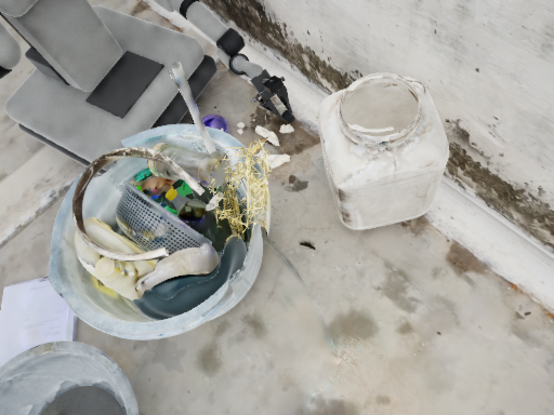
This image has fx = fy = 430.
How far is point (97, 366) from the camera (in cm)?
102.5
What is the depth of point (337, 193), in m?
0.91
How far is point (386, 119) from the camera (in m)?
1.05
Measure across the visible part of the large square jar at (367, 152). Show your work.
Physical span ≈ 23.5 cm
Endpoints: (324, 163), (445, 133)
Span in the image = sqrt((445 - 324)^2 + (163 - 133)^2) = 125 px
